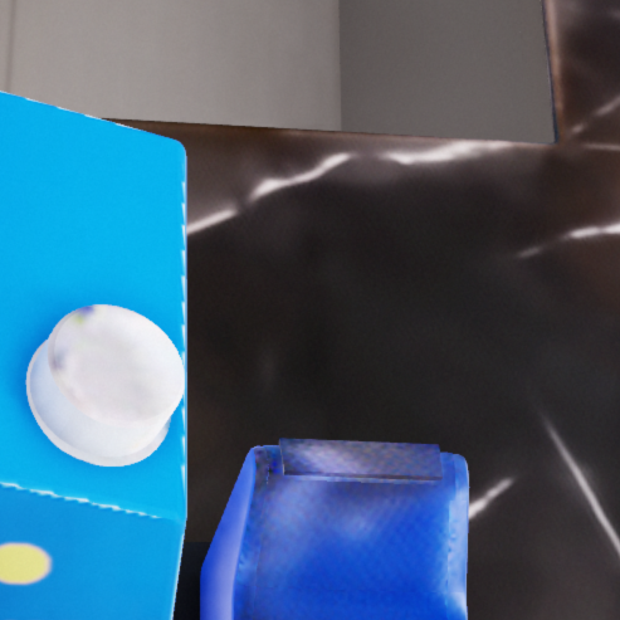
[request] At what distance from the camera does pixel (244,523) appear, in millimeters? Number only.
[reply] 596
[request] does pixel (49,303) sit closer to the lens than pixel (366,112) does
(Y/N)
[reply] Y
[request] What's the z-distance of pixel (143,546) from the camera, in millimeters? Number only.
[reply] 460
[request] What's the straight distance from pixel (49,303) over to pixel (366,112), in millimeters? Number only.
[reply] 1303
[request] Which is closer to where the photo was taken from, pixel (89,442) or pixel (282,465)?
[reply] pixel (89,442)
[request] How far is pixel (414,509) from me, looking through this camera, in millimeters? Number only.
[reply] 596
